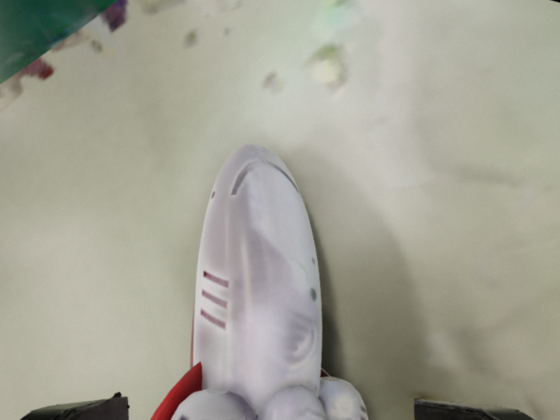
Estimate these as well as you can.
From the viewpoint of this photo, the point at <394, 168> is 17.8cm away.
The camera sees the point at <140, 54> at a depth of 22.6cm.
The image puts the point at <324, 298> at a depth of 17.8cm.
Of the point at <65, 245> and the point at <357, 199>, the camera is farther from the point at <65, 245>.
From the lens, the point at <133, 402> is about 19.5cm away.
